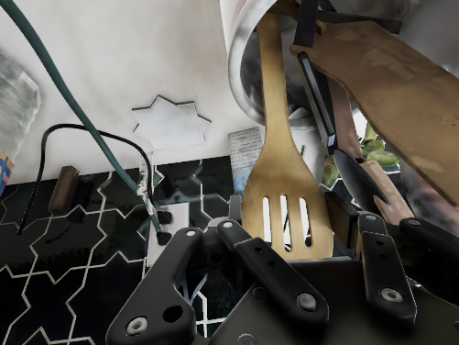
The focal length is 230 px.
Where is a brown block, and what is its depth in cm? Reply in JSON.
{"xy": [61, 196], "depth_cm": 45.6}
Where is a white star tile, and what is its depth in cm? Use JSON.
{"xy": [187, 127], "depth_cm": 43.0}
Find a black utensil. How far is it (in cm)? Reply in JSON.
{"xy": [306, 64], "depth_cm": 16.2}
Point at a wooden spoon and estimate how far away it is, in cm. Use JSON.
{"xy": [278, 179], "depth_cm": 16.6}
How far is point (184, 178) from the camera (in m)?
0.51
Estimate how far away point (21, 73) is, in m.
0.30
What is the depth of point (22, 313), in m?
0.38
